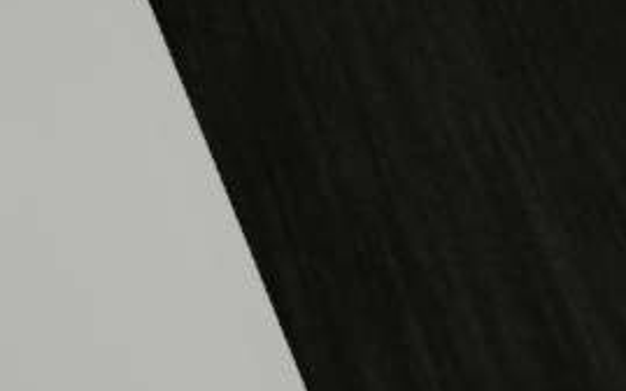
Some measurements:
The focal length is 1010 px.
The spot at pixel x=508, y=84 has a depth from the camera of 1.29 m.
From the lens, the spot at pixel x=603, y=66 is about 1.33 m away.
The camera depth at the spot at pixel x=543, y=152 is 1.25 m.
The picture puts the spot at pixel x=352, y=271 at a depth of 1.13 m.
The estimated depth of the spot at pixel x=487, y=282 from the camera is 1.14 m.
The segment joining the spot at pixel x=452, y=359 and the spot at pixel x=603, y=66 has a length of 0.48 m.
